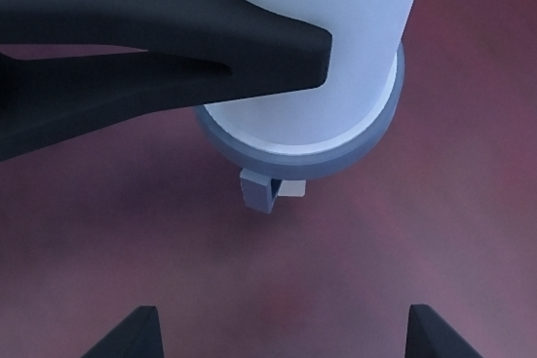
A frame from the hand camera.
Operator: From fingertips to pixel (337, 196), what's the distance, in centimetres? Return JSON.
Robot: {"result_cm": 18.9}
